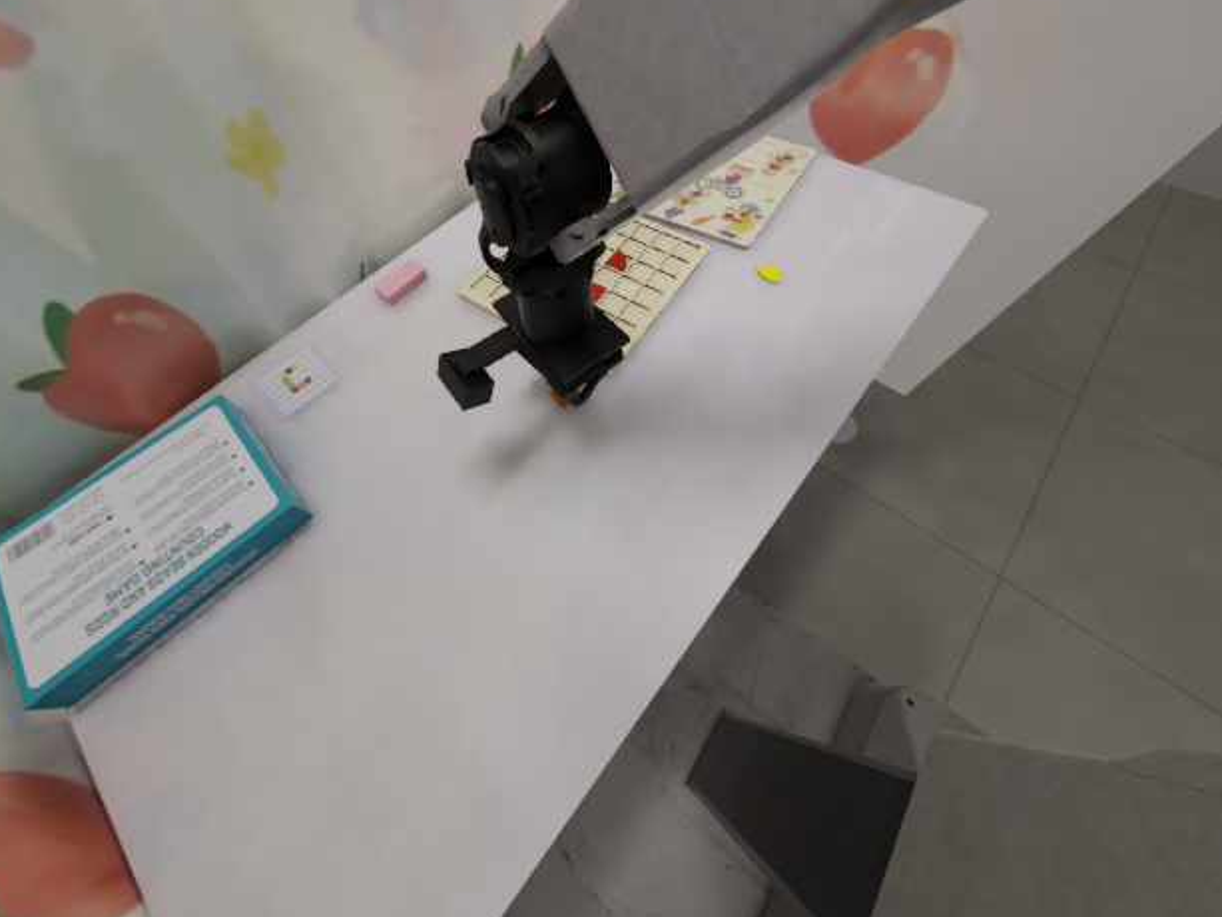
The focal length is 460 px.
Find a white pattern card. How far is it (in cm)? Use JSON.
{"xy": [280, 385], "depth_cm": 49.6}
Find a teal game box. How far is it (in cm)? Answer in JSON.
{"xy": [130, 587], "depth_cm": 36.7}
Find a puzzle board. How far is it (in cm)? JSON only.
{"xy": [776, 186], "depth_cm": 58.7}
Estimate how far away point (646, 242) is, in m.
0.556
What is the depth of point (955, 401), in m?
1.233
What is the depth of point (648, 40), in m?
0.190
